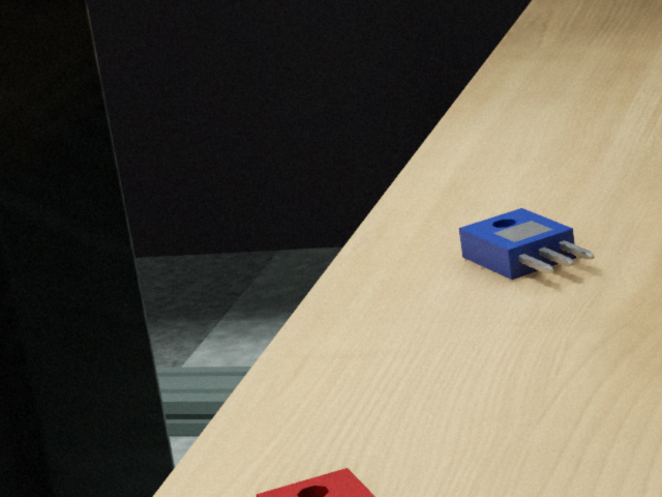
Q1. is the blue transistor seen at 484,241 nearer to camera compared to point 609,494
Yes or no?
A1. no

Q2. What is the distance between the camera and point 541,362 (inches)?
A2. roughly 25.9 inches

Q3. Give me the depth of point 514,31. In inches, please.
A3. roughly 40.7 inches

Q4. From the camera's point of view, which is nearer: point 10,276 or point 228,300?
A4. point 10,276

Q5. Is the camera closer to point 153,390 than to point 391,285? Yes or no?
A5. no

